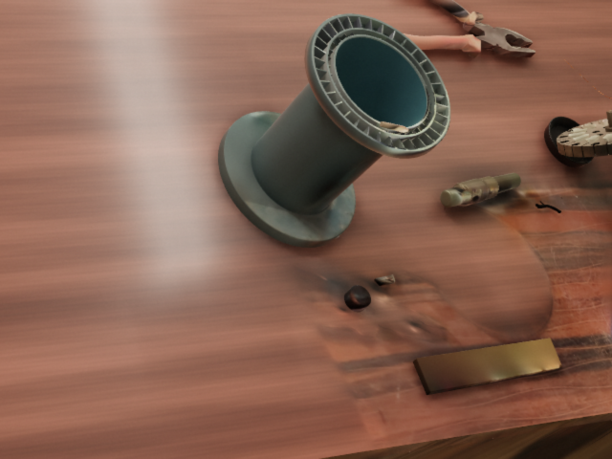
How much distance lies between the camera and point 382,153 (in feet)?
7.062

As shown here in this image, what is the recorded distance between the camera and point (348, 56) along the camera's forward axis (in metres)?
2.231

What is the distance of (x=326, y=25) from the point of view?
219.9 centimetres

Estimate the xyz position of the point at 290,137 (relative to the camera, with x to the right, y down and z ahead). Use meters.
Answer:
(-0.015, -0.087, 2.222)

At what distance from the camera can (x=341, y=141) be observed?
2.186 metres

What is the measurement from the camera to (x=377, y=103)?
2.265 metres

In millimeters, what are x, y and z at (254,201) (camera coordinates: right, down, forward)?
(-49, -27, 2252)

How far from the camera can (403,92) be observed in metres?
2.241

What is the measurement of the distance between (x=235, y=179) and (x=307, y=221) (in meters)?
0.082

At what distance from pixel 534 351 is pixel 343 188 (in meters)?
0.272

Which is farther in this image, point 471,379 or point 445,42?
point 445,42

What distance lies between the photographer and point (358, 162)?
221.0 centimetres

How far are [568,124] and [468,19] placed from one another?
0.160 m

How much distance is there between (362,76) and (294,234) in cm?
16.5

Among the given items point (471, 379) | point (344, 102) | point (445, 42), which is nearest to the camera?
point (344, 102)

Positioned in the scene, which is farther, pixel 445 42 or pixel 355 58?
pixel 445 42

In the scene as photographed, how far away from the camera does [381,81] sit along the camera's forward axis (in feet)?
7.389
